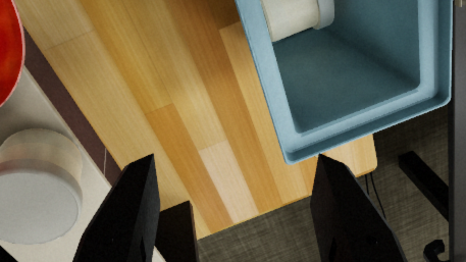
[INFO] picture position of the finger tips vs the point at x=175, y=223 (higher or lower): higher
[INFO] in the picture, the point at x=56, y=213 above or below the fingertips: below
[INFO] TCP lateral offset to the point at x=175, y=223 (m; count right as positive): -0.053
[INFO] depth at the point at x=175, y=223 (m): 0.407
